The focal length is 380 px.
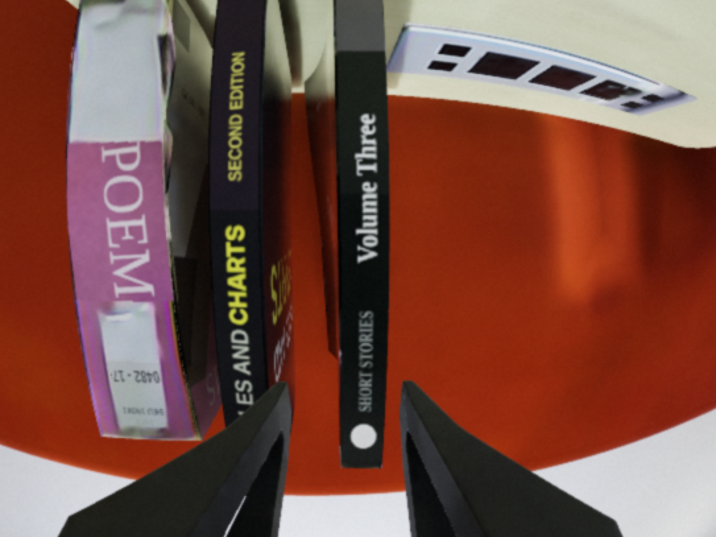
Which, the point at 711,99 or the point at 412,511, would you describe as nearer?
the point at 412,511

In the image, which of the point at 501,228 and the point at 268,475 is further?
the point at 501,228

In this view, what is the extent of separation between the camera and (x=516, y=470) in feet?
0.18

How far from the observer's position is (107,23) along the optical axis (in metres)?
0.11

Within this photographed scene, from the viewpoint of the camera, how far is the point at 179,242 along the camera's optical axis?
139 mm

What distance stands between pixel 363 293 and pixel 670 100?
11.03 inches

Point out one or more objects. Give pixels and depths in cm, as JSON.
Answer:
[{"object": "silver socket strip", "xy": [566, 69], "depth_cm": 19.3}, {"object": "black hardcover book", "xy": [245, 0], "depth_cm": 10.7}]

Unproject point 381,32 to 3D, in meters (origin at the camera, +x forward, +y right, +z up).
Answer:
(0.112, 0.009, 0.079)

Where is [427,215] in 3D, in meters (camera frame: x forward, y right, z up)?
(0.308, 0.057, 0.043)

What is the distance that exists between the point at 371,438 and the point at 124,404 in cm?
10.4

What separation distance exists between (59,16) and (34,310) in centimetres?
30.5

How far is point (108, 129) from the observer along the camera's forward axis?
117 millimetres

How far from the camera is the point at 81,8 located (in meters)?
0.10

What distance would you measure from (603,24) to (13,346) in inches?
21.41

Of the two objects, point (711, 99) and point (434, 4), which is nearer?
point (434, 4)

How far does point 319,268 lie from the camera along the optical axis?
0.998 ft

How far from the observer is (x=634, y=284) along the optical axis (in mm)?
341

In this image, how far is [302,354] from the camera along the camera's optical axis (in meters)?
0.31
